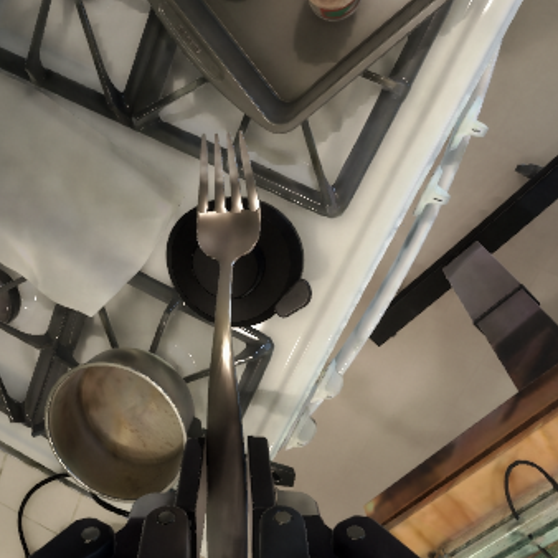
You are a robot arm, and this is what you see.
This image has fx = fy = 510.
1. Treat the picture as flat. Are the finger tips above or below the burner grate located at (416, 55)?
Below
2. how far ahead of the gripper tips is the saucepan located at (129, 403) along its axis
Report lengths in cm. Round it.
Roughly 37 cm
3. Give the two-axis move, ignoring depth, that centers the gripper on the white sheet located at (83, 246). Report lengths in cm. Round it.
16 cm to the left, 1 cm up
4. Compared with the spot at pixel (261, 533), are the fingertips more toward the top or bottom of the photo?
Top
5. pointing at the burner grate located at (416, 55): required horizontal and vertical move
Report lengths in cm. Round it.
16 cm to the right, 19 cm up
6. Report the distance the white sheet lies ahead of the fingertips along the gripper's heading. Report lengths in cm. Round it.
Roughly 38 cm
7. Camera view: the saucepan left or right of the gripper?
Left
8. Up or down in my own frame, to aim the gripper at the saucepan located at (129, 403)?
Down
